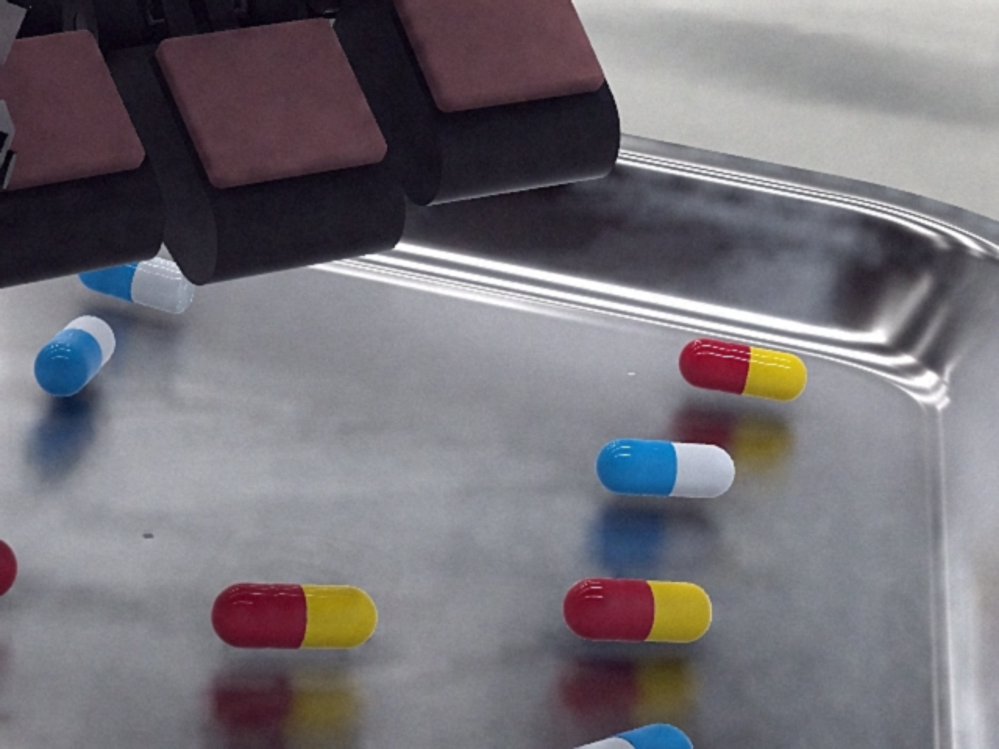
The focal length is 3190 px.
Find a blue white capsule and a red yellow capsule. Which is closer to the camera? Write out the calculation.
Blue white capsule: at (701, 479), depth ≈ 43.2 cm
Red yellow capsule: at (248, 610), depth ≈ 36.1 cm
Depths: 36.1 < 43.2
Closer to the camera: red yellow capsule
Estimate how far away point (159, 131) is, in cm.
38.6
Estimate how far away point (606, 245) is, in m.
0.512
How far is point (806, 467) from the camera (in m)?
0.458
